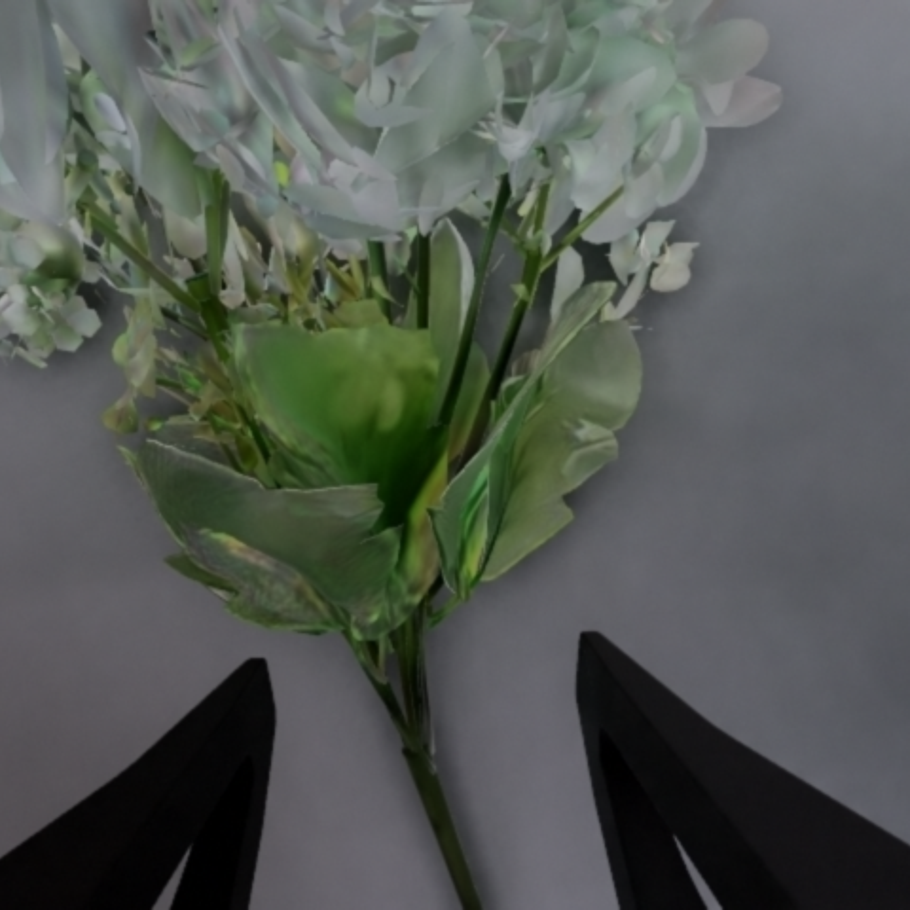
### Which way should you move, and how far in each direction, so you point directly at pixel column 313, row 776?
(A) 3.1 cm left, 8.2 cm down
(B) 3.1 cm right, 8.2 cm down
(C) 3.1 cm left, 8.2 cm up
(D) 3.1 cm right, 8.2 cm up
A

### Distance, please: fingertips to pixel column 907, row 237.
(A) 16.8 cm
(B) 29.9 cm
(C) 9.4 cm
A

### What's the remaining forward stroke to pixel column 313, row 776?
(A) 6.6 cm
(B) 4.4 cm
B

